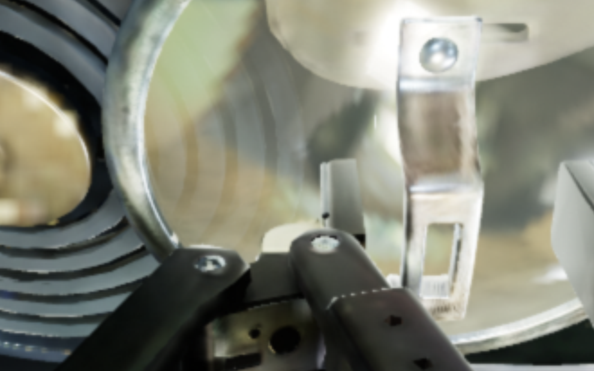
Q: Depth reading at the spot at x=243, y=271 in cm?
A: Looks like 12 centimetres.
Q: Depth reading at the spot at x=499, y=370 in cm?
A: Looks like 10 centimetres.
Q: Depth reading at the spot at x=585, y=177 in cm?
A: Looks like 15 centimetres.
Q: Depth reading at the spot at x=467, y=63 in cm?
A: Looks like 17 centimetres.
